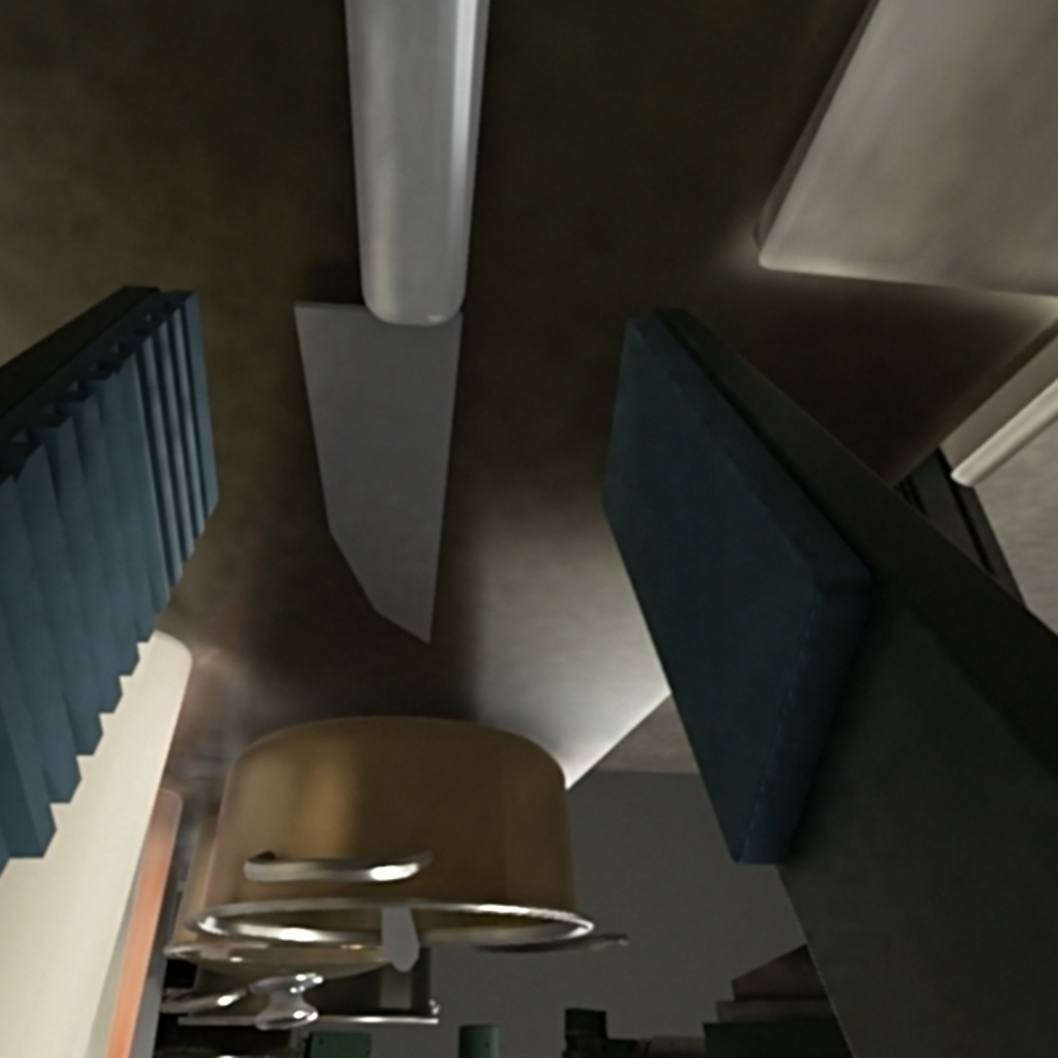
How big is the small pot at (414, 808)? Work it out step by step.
True span: about 17.6 cm
Edges: (216, 832), (570, 832)
Apparent span = 570 - 216 = 354 px
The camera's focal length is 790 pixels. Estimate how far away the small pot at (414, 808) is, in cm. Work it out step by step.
Distance from the camera = focal length * true span / apparent span = 790 * 17.6 / 354 = 39.3 cm
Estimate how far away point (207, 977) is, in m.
0.68
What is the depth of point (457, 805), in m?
0.37
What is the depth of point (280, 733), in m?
0.40
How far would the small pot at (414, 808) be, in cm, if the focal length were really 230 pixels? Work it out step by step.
Distance from the camera = focal length * true span / apparent span = 230 * 17.6 / 354 = 11.4 cm
